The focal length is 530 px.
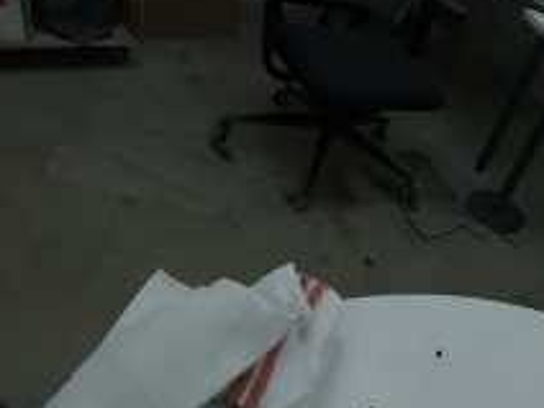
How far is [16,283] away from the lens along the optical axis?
1405 mm

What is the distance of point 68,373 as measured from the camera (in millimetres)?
1232

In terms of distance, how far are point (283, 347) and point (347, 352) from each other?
0.399 ft

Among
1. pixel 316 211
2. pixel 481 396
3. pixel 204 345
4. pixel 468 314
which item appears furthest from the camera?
pixel 316 211

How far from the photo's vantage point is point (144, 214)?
1.660 meters

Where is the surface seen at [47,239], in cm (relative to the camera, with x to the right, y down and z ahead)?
(-53.7, 10.3, 152.8)

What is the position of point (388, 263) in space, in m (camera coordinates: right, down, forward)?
(0.373, 0.188, 1.661)

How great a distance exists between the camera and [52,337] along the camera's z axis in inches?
51.14

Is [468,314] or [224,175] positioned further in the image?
[224,175]

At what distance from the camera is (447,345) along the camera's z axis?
1.571 ft

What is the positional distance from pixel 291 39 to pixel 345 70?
20.0 cm

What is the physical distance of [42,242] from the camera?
4.981ft

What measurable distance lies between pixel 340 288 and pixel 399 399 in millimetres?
1122

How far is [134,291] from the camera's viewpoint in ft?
4.699

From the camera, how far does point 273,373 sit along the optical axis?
0.340 m

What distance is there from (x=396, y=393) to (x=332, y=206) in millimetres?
1425

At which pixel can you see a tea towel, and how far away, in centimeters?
(193, 373), 32.0 centimeters

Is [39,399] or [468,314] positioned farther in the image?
[39,399]
